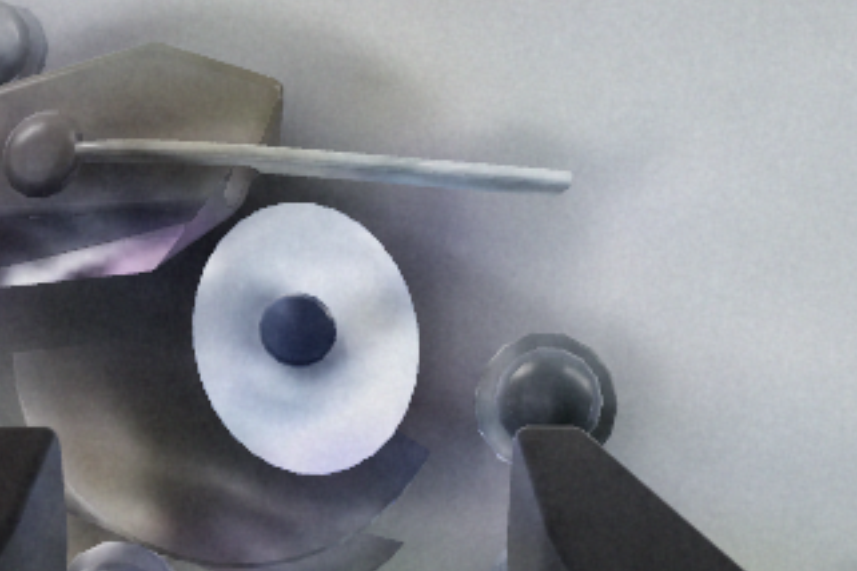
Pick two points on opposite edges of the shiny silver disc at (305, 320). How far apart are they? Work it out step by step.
Actual size: about 2.1 cm
Edges: (305, 202), (305, 472)
Size in the image = 472 - 202 = 270 px
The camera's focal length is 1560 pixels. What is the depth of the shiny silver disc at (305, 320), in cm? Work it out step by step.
Distance from the camera = focal length * actual size / size in the image = 1560 * 2.1 / 270 = 12.1 cm
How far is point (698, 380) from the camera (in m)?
0.134
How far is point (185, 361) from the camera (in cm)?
13.7
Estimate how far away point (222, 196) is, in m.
0.128
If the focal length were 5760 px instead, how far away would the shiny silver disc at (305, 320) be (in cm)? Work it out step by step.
Distance from the camera = focal length * actual size / size in the image = 5760 * 2.1 / 270 = 44.8 cm
